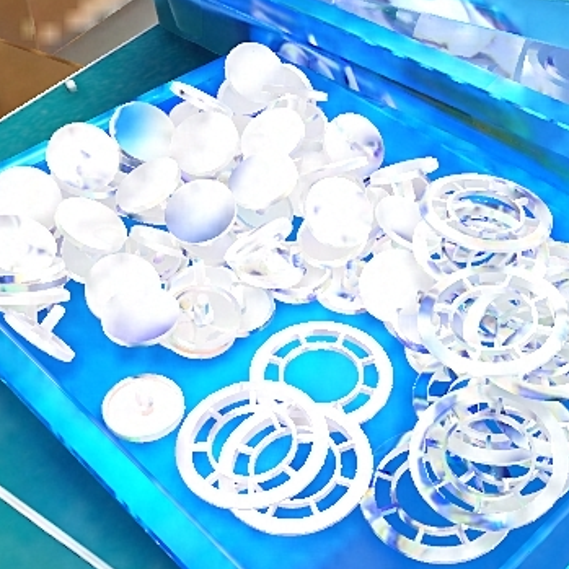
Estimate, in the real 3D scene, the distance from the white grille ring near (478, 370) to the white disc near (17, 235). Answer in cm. ~20.3 centimetres
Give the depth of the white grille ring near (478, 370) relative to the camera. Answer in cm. Roughly 38.9 centimetres from the viewpoint.
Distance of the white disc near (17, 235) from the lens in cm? Estimated at 45.0 centimetres.
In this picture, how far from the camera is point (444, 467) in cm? The depth is 38.3 centimetres.
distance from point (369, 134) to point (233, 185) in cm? I get 7.7 centimetres.
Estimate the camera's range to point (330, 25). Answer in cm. Maybe 50.6 centimetres.
